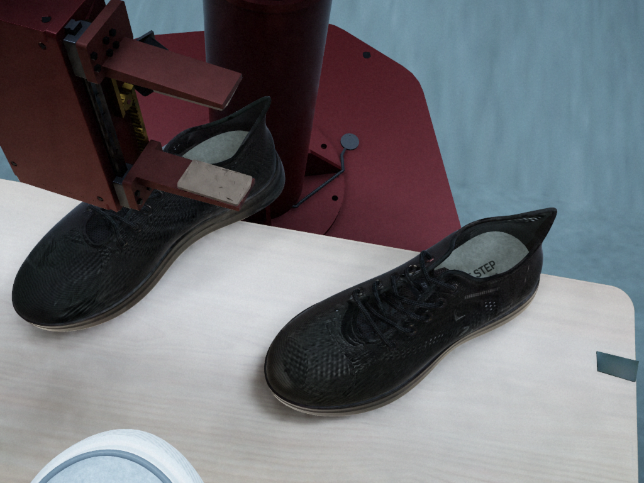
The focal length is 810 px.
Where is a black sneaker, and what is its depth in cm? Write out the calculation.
Pixel: (368, 320)
Endpoints: (274, 394), (543, 253)
Apparent span = √((543 − 274)² + (394 − 253)²) = 304 px
Actual span ≈ 26.0 cm
Distance from the camera = focal length × actual span ÷ apparent span = 810 × 26.0 ÷ 304 = 69.3 cm
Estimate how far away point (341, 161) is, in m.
1.188
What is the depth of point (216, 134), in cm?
77.5
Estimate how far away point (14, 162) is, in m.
0.505
